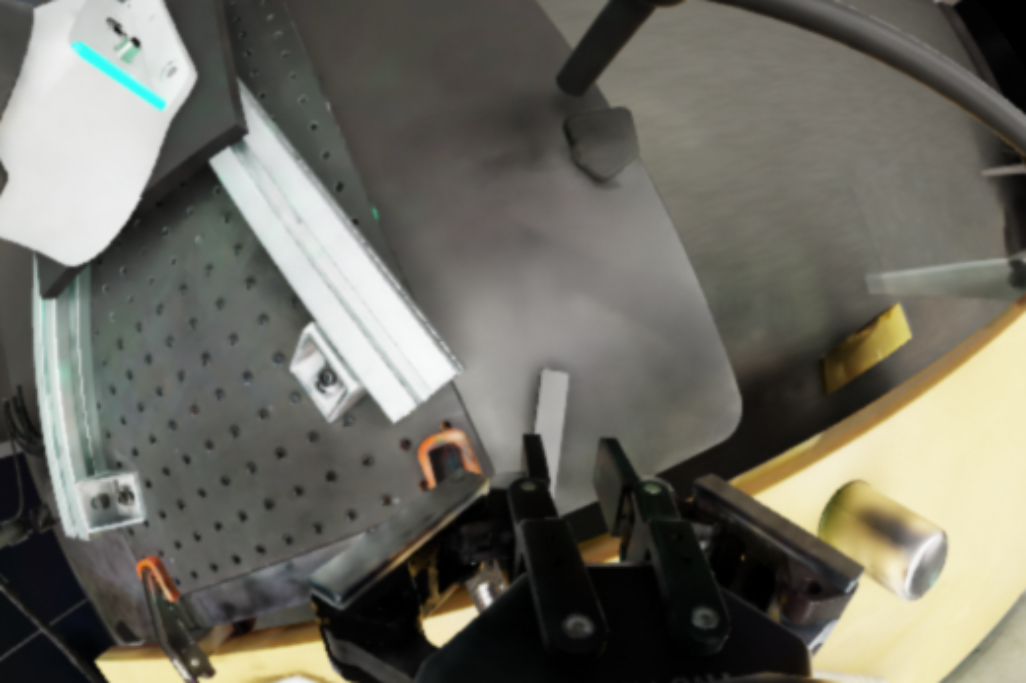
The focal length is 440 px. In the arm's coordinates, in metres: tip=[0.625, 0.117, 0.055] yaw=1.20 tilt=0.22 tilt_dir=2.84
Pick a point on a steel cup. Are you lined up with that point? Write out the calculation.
Steel cup: pixel (867, 514)
Where the gripper would land: (551, 427)
Gap right in the image ≈ 0.222 m
Gap up in the image ≈ -0.048 m
Image right, in the arm's axes = (cos(yaw), sin(yaw)) = (cos(1.20), sin(1.20)) = (0.362, 0.932)
Image up, in the arm's axes = (-sin(yaw), cos(yaw)) = (-0.932, 0.362)
Move = gap right × image right + gap up × image up = 0.222 × (0.362, 0.932) + (-0.048) × (-0.932, 0.362) = (0.125, 0.190) m
Goal = tip + move = (0.625, 0.117) + (0.125, 0.190) = (0.750, 0.307) m
Length of the move = √(0.125² + 0.190²) = 0.227 m
Lined up (within 0.02 m)? 0.227 ≥ 0.02, so no
